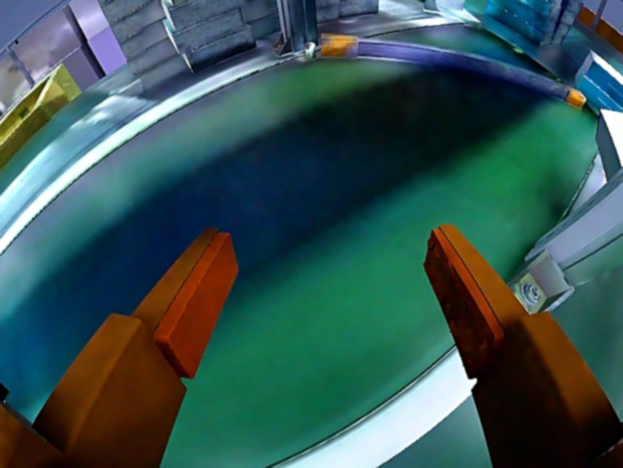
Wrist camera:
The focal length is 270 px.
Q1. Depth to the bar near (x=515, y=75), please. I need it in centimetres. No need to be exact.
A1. Approx. 30 centimetres

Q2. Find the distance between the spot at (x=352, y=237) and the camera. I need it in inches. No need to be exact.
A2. Approx. 8 inches

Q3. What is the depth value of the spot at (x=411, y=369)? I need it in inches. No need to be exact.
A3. Approx. 6 inches

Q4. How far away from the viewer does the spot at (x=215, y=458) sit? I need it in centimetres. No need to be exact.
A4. Approx. 14 centimetres

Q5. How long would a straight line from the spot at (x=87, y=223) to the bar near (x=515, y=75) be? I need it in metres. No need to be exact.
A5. Approx. 0.64 metres

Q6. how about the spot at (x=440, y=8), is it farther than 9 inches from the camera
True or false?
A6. True

